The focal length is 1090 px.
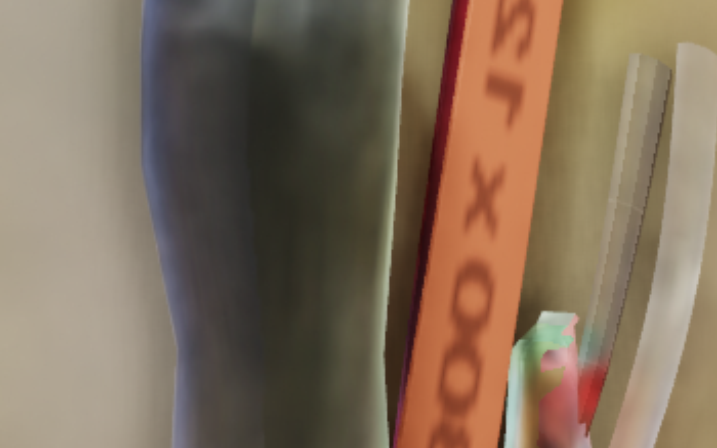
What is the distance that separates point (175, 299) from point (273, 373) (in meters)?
0.015

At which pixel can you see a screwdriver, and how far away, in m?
(224,39), 0.120 m

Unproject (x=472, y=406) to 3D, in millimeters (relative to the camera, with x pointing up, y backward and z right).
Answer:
(-25, -149, 15)

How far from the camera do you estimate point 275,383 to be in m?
0.122

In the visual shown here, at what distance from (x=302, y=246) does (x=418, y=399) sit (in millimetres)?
34

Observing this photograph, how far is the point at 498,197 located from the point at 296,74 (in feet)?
0.145

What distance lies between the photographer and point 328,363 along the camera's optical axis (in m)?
0.125

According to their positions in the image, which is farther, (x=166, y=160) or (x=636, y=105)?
(x=636, y=105)

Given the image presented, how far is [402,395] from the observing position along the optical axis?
0.156 meters

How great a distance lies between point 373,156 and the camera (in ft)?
0.420

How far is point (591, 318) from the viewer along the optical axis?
0.500 ft

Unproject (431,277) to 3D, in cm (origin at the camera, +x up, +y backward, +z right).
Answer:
(-0.7, -14.8, 1.0)

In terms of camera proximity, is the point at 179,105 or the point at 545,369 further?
the point at 545,369

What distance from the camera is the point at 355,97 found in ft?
0.410

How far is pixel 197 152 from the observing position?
12.1 cm

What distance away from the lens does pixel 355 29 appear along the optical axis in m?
0.125

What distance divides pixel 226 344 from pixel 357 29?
0.039m

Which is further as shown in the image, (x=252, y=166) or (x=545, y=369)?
(x=545, y=369)
